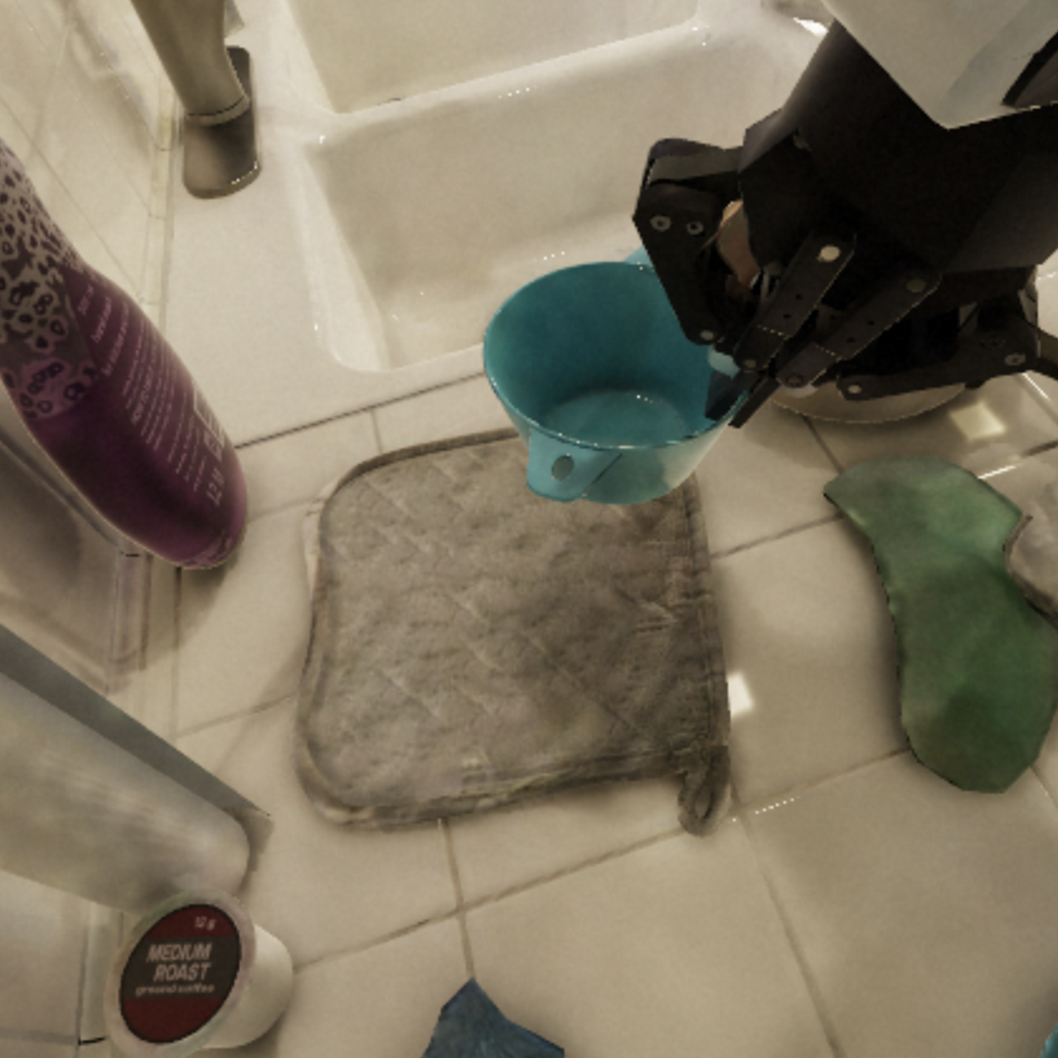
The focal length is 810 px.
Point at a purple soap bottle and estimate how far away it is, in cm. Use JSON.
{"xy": [134, 462], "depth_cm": 34.4}
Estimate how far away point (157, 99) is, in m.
0.73
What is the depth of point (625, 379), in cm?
35.3
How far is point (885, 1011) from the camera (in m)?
0.27
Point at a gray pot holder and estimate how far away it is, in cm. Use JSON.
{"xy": [482, 691], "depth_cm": 34.9}
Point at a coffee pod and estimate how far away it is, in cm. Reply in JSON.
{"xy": [185, 963], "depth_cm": 26.2}
